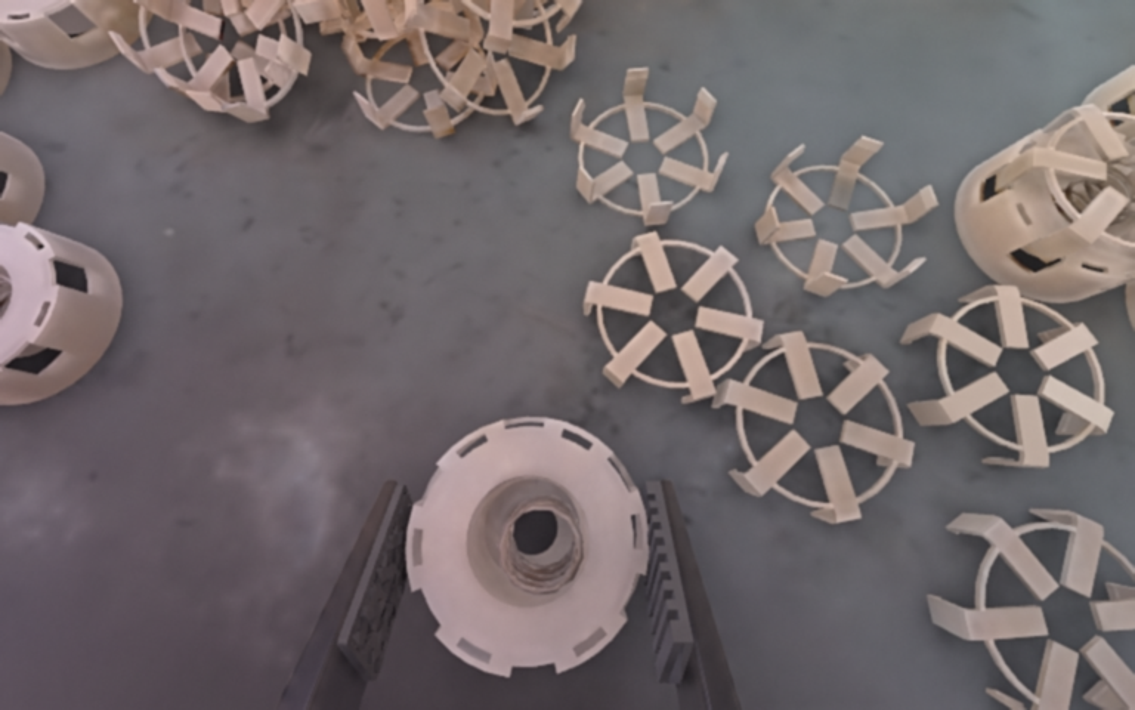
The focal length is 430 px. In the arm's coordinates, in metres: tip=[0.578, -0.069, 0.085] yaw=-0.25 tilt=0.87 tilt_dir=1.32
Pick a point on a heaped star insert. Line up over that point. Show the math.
Heaped star insert: pixel (220, 64)
Where the gripper would land: (537, 497)
Offset right in the image ≈ -0.132 m
Offset up in the image ≈ 0.171 m
Image right, in the arm's axes = (cos(yaw), sin(yaw)) = (cos(-0.25), sin(-0.25)) = (0.969, -0.247)
Image up, in the arm's axes = (-sin(yaw), cos(yaw)) = (0.247, 0.969)
Move = offset right * image right + offset up * image up = -0.132 * (0.969, -0.247) + 0.171 * (0.247, 0.969) = (-0.086, 0.198) m
Goal = tip + move = (0.578, -0.069) + (-0.086, 0.198) = (0.492, 0.129) m
Length of the move = sqrt((-0.086)^2 + 0.198^2) = 0.216 m
Lined up before the move (within 0.02 m)? 0.216 >= 0.02, so no
